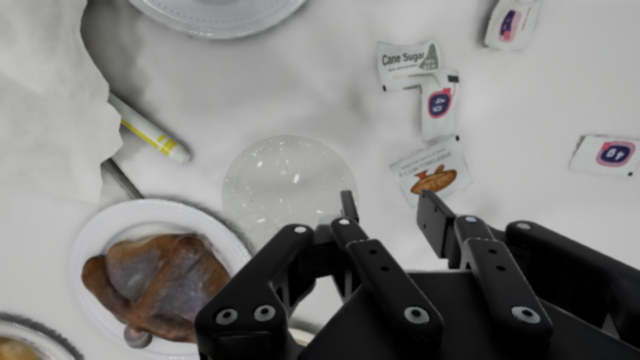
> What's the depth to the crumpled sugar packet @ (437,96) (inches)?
Approximately 9.3 in
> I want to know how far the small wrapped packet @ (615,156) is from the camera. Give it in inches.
Approximately 10.2 in
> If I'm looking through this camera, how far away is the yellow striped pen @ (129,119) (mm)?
Approximately 241 mm
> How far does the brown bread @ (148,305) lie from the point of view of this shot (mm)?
Approximately 260 mm
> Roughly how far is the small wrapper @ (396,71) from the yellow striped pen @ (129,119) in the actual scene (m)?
Approximately 0.218 m
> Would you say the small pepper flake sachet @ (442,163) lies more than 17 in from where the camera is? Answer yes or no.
No
